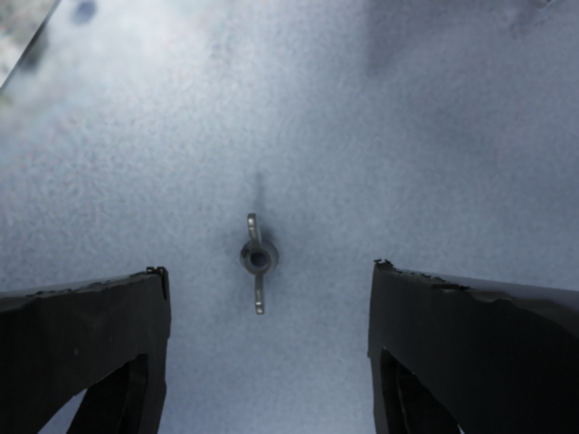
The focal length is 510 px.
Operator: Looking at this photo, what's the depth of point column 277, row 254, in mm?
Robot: About 122 mm from the camera.
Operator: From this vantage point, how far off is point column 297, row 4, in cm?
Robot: That's 11.7 cm.
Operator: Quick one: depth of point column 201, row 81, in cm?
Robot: About 11.9 cm from the camera.
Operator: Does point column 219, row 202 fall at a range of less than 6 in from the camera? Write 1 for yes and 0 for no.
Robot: 1
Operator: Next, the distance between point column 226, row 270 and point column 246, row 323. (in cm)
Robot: I get 1.4 cm.
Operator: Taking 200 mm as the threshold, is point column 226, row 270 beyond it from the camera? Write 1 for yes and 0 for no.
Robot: 0
